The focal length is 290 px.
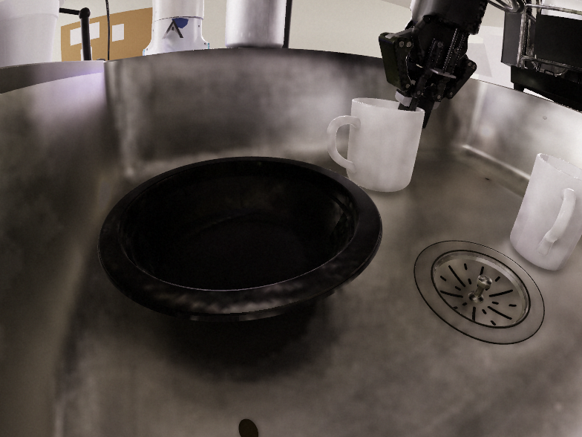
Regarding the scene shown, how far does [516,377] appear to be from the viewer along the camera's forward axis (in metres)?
0.103

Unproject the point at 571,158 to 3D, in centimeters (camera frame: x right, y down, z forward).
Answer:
(36.8, -8.0, 23.9)

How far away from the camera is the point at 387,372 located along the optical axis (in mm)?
120

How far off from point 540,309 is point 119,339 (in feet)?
0.886

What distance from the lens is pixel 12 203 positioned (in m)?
0.080

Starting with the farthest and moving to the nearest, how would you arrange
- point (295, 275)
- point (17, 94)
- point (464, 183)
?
point (464, 183)
point (295, 275)
point (17, 94)

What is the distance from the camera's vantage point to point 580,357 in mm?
96

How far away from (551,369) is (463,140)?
41.9cm

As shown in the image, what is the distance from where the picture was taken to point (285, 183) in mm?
240

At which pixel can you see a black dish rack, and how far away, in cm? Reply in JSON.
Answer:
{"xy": [567, 36], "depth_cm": 22.0}

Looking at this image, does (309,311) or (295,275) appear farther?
(295,275)

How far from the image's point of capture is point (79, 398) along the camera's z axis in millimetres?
86

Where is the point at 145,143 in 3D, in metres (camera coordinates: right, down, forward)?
(-0.163, -0.083, 0.284)

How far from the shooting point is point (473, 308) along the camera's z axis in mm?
166

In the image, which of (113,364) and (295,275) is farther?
(295,275)

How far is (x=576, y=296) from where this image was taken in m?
0.142

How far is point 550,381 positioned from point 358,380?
0.115 metres

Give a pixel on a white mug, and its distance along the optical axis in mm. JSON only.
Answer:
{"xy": [370, 160], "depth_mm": 272}

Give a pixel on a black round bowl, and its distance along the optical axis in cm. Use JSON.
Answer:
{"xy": [197, 259], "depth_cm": 19.2}

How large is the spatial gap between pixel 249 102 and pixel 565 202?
316 millimetres
